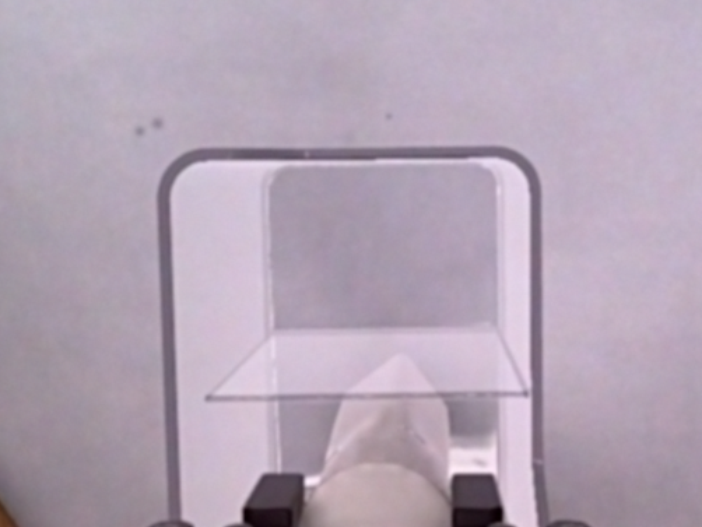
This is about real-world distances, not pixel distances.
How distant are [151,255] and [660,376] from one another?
13.0 cm

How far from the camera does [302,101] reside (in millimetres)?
270

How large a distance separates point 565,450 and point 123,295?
0.117m

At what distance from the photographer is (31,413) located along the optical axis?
0.924 feet

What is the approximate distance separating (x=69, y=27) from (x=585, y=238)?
13.6 centimetres

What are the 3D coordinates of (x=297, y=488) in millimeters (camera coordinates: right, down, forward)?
(-8, 36, 177)

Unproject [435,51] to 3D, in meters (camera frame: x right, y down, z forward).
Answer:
(0.021, -0.052, 0.266)

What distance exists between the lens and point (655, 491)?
10.71 inches

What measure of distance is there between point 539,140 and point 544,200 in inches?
0.58

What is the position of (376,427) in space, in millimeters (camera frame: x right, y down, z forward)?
(5, 29, 197)

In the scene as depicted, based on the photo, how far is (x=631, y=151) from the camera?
0.869ft

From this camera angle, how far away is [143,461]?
0.921 feet

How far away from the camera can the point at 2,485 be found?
0.284 meters

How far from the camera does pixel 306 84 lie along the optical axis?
0.269 meters

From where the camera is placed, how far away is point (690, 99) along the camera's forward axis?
0.263 metres

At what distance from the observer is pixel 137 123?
0.273 meters
